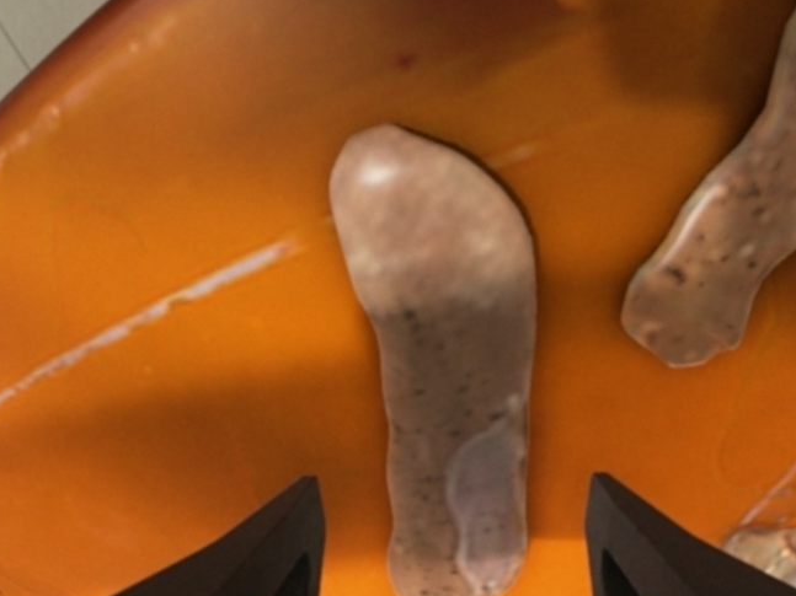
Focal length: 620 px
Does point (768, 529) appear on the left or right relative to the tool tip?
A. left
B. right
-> B. right
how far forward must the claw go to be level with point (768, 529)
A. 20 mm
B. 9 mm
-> A. 20 mm
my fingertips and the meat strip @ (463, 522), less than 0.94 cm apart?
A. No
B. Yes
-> A. No
